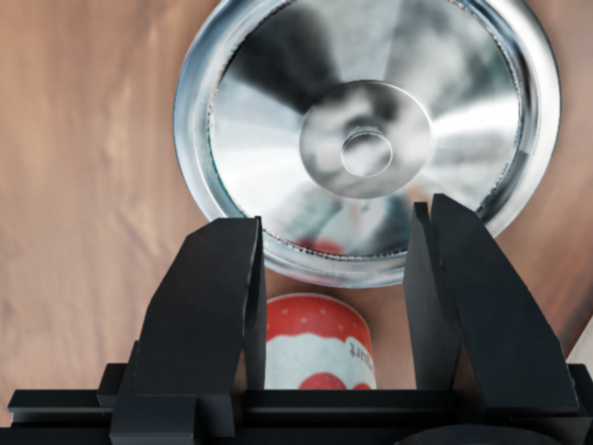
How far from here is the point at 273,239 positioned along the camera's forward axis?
0.576 feet

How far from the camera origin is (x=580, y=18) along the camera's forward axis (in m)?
0.138

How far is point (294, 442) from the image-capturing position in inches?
3.27

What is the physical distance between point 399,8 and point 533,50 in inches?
1.30

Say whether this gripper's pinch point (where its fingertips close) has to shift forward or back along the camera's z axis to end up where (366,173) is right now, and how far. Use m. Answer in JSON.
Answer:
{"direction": "forward", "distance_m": 0.029}

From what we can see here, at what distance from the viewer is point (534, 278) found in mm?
185

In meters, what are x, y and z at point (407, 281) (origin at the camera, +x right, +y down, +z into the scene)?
(0.023, 0.012, 0.124)

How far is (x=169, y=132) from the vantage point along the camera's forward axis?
0.515ft

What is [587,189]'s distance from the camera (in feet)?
0.543

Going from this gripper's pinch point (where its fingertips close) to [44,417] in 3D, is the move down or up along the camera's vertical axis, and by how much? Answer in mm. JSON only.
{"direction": "down", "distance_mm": 23}

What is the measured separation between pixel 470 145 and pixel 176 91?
0.251ft

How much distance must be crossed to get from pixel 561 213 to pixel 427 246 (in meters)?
0.087

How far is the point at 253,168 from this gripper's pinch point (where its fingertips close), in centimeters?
4.7

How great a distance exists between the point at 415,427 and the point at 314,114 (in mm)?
87

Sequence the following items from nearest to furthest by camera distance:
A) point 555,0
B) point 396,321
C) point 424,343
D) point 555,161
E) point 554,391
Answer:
point 554,391 < point 424,343 < point 555,0 < point 555,161 < point 396,321

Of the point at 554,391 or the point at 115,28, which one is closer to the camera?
the point at 554,391

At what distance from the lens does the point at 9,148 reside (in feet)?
0.527

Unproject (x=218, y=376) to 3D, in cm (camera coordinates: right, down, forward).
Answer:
(-1.1, 2.1, 8.1)

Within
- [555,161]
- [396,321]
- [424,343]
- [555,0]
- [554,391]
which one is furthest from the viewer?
[396,321]

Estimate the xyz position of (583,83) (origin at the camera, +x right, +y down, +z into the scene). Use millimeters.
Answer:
(72, -35, 148)

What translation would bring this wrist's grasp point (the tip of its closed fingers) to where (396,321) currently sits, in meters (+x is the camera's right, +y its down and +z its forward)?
(0.024, 0.026, 0.072)

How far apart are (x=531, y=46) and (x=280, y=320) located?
10.1 centimetres

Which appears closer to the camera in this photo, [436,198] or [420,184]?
[436,198]

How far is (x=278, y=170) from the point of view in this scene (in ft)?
0.526

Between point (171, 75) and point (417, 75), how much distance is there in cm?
6.0

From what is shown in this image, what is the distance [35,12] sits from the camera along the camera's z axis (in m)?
0.140

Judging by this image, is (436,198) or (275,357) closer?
(436,198)
